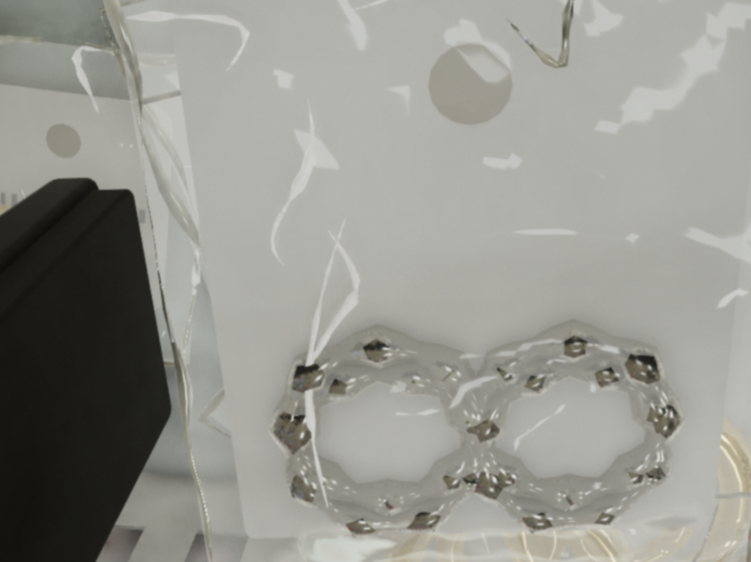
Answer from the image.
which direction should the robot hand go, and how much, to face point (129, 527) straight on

2 inches left / 2 inches down

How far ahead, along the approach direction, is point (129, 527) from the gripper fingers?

1 inch

